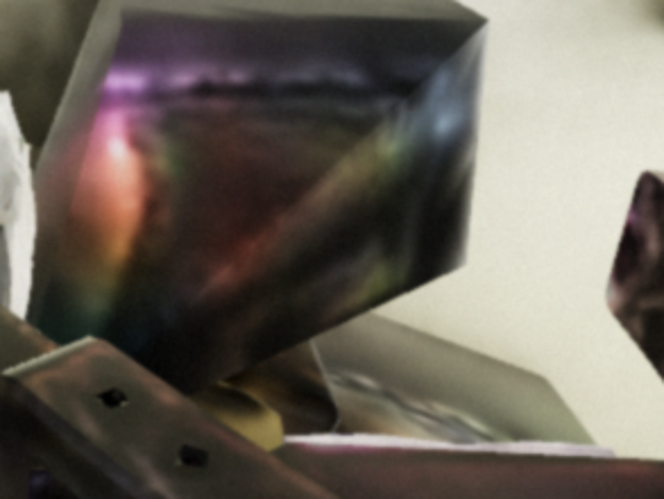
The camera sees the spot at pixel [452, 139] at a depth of 19.8 cm.
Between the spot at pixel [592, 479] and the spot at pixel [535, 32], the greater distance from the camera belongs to the spot at pixel [535, 32].
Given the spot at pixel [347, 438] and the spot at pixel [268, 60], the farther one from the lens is the spot at pixel [268, 60].
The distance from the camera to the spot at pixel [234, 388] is 19.5 cm.
